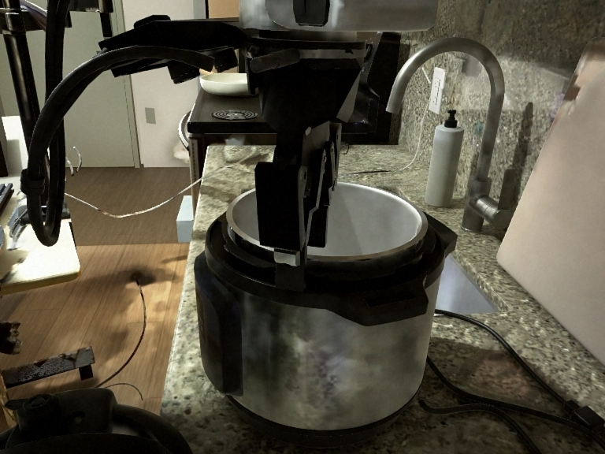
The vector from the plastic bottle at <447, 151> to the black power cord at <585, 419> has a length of 62 centimetres.
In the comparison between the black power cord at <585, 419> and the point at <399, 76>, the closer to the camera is the black power cord at <585, 419>.
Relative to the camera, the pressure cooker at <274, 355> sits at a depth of 40 centimetres.
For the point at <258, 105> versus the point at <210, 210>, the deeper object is the point at <258, 105>.
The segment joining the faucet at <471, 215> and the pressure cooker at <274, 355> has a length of 65 centimetres.
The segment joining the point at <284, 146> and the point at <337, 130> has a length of 9 centimetres.
